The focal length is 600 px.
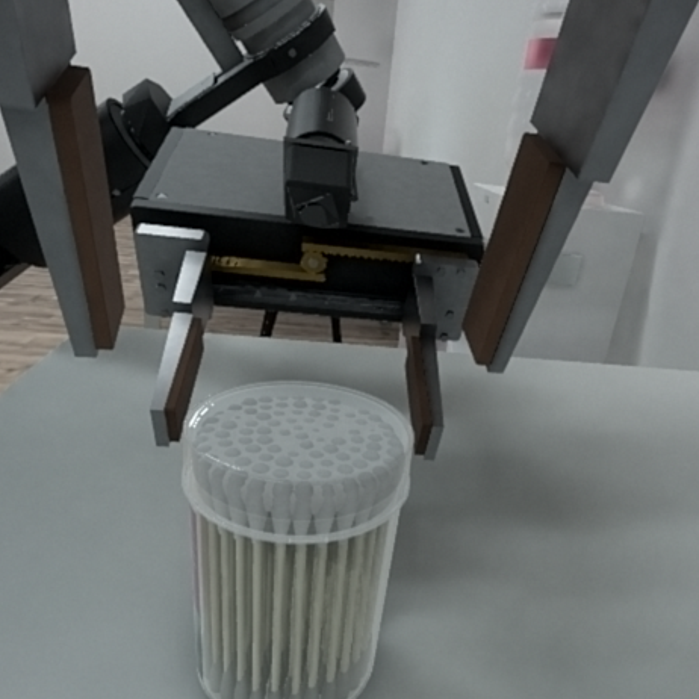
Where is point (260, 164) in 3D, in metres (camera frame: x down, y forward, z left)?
(-0.083, 0.285, 0.038)

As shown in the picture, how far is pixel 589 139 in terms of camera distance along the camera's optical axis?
0.316 ft

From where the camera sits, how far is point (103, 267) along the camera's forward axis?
0.112 meters

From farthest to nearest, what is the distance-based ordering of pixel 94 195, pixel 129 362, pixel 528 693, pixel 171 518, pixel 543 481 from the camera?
pixel 129 362
pixel 543 481
pixel 171 518
pixel 528 693
pixel 94 195

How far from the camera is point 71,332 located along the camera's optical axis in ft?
0.379

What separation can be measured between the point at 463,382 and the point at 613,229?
93.3 centimetres

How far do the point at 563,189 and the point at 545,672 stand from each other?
0.148m

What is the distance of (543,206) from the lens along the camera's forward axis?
108 mm

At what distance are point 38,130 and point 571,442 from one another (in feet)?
1.004

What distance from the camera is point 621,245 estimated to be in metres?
1.192

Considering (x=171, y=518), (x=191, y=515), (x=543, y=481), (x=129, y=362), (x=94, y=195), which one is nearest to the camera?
(x=94, y=195)

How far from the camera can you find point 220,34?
39.0 centimetres

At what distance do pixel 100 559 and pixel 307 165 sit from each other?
0.157 m

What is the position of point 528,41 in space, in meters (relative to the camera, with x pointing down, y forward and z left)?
(-0.590, 1.184, -0.352)

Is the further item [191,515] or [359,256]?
[359,256]

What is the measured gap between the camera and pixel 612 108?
3.63 inches

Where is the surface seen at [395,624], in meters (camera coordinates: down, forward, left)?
(0.091, 0.191, -0.016)

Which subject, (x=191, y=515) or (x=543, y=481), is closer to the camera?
(x=191, y=515)

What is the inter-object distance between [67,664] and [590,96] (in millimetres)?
190

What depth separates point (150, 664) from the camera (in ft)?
0.561

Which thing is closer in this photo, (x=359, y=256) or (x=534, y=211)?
(x=534, y=211)

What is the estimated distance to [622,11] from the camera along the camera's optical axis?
0.090 metres

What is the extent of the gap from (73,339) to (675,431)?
35.7cm
